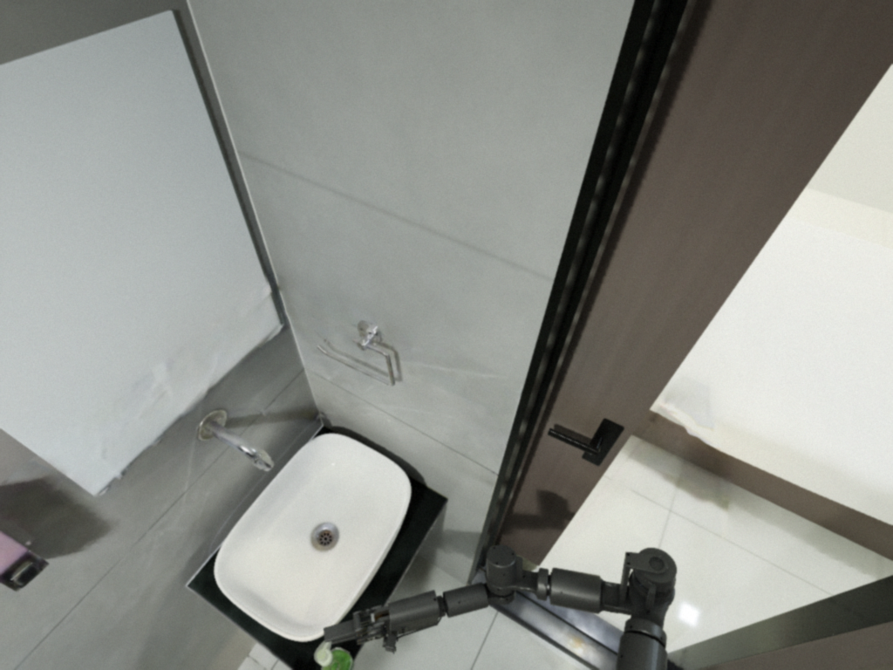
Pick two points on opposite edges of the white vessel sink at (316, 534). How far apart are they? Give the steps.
True span: about 34.7 cm
Edge pixels: (261, 493), (373, 577)
Apparent span = sqrt((373 - 261)^2 + (577 - 493)^2) = 140 px
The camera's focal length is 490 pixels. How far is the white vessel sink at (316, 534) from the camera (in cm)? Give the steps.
Distance = focal length * true span / apparent span = 490 * 34.7 / 140 = 121.5 cm
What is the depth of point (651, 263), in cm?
78.7
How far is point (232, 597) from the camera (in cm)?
106.1
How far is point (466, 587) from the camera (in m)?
0.983
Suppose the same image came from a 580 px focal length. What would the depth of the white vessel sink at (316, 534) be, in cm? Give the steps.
Distance = focal length * true span / apparent span = 580 * 34.7 / 140 = 143.8 cm
